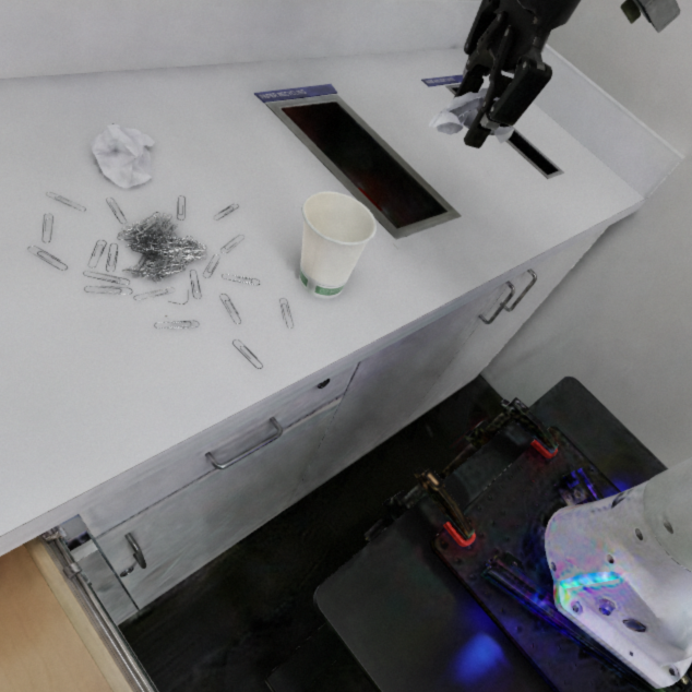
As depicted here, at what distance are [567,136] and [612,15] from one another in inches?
8.69

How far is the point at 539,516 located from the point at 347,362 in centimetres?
33.3

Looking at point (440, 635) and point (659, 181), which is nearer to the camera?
point (440, 635)

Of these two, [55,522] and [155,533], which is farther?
[155,533]

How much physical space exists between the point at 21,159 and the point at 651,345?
1.352 m

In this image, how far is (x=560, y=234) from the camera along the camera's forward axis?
92.2cm

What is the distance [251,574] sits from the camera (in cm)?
116.1

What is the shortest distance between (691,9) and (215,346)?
44.19 inches

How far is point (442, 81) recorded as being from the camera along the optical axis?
1164 mm

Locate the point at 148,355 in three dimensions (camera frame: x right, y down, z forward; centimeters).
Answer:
(-21.0, 1.6, 52.1)

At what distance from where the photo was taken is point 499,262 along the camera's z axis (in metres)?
0.809

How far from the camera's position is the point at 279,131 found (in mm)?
855

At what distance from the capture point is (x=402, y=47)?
1184mm

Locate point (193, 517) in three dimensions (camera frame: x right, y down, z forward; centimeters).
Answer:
(-25.0, 28.9, 75.0)

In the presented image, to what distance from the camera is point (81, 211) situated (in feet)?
2.048

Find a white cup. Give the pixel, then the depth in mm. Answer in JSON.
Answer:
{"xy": [337, 214], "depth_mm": 629}

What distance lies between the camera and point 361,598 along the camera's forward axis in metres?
0.485

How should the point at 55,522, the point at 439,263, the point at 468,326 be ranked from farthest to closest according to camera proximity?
the point at 468,326 > the point at 439,263 > the point at 55,522
